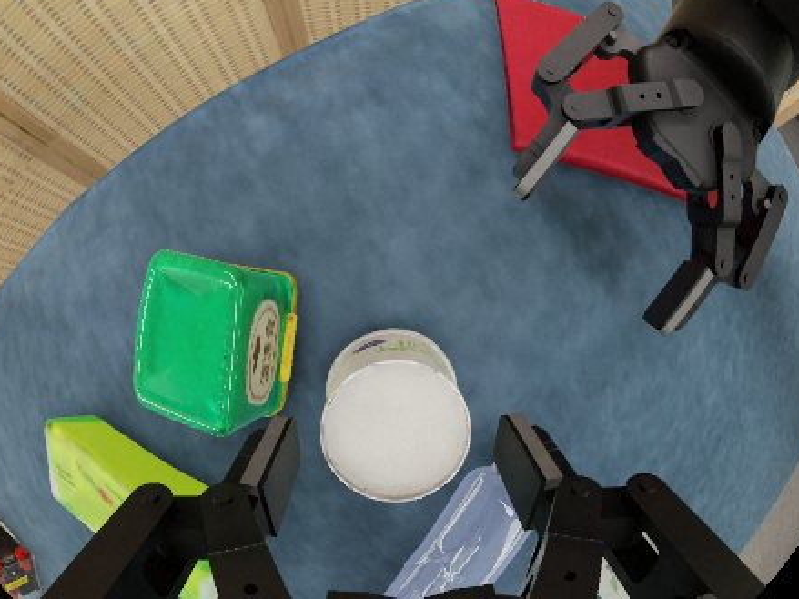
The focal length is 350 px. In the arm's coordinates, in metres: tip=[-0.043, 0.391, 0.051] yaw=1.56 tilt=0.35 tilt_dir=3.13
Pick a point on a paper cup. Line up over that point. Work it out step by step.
Paper cup: at (379, 416)
Where the gripper would land: (398, 437)
Error right in the picture: about -0.006 m
Error up in the picture: about 0.008 m
Picture right, in the arm's axes = (cos(yaw), sin(yaw)) = (cos(1.56), sin(1.56)) = (0.011, 1.000)
Picture up, in the arm's axes = (-sin(yaw), cos(yaw)) = (-1.000, 0.011)
Move = error right * picture right + error up * picture up = -0.006 * (0.011, 1.000) + 0.008 * (-1.000, 0.011) = (-0.008, -0.006) m
Target = tip + move = (-0.043, 0.391) + (-0.008, -0.006) = (-0.051, 0.385) m
Distance to move = sqrt((-0.008)^2 + (-0.006)^2) = 0.010 m
Lined up to begin with (within 0.02 m)? 0.010 < 0.02, so yes
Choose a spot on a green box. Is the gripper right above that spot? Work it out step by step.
Green box: at (190, 345)
Where the gripper would land: (398, 437)
Error right in the picture: about -0.093 m
Error up in the picture: about 0.028 m
Picture right, in the arm's axes = (cos(yaw), sin(yaw)) = (cos(1.56), sin(1.56)) = (0.011, 1.000)
Picture up, in the arm's axes = (-sin(yaw), cos(yaw)) = (-1.000, 0.011)
Move = error right * picture right + error up * picture up = -0.093 * (0.011, 1.000) + 0.028 * (-1.000, 0.011) = (-0.029, -0.093) m
Target = tip + move = (-0.043, 0.391) + (-0.029, -0.093) = (-0.072, 0.298) m
Distance to move = sqrt((-0.029)^2 + (-0.093)^2) = 0.097 m
Lined up (within 0.02 m)? 0.097 >= 0.02, so no
